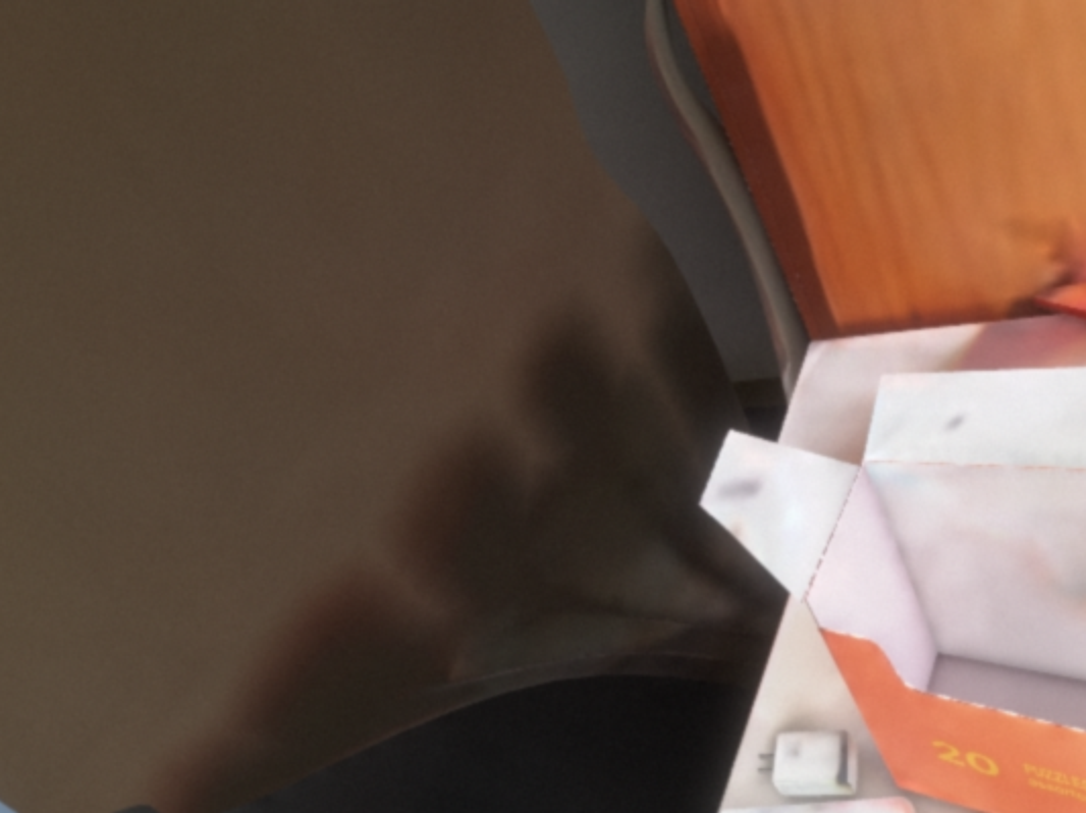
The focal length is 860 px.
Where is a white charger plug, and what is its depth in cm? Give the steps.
Pixel: (795, 769)
Edges: (774, 762), (855, 762)
Apparent span = 855 - 774 = 81 px
Physical span ≈ 6.2 cm
Distance = focal length * physical span / apparent span = 860 * 6.2 / 81 = 65.8 cm
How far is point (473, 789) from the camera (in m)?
1.813
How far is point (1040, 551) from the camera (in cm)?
57.9
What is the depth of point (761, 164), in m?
0.841
